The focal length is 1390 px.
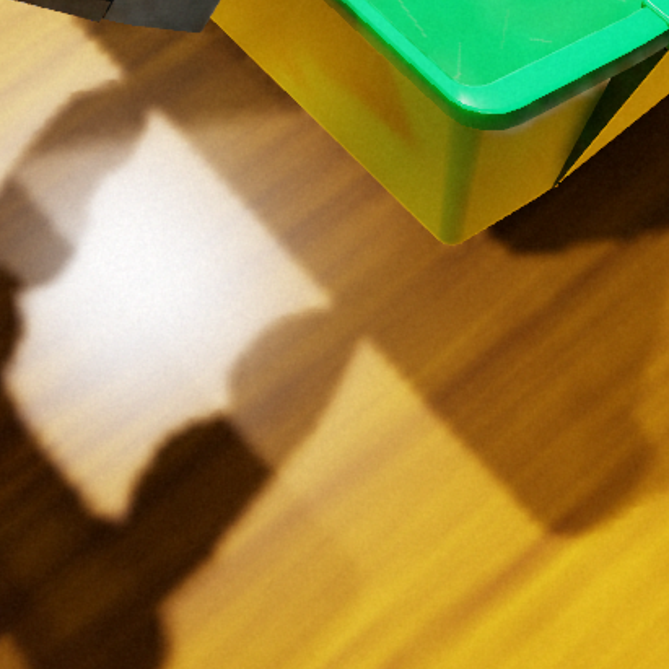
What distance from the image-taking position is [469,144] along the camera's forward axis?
428 mm

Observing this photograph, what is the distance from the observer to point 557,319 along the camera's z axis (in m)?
0.55

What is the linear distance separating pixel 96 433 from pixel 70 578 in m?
0.06

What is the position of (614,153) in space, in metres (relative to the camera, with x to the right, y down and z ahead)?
(0.118, -0.076, 0.574)

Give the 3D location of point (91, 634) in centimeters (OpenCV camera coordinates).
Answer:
(-8.6, 10.7, 50.7)

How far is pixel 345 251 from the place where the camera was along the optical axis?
22.06 inches

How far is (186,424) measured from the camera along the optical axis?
53.5 cm

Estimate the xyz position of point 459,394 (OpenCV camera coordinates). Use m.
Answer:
(0.049, 0.023, 0.537)

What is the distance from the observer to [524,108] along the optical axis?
1.273 feet

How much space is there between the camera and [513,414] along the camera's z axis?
53.3 cm

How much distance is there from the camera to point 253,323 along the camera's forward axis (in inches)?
21.65

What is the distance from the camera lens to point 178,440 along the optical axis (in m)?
0.53

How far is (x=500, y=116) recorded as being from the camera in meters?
0.39
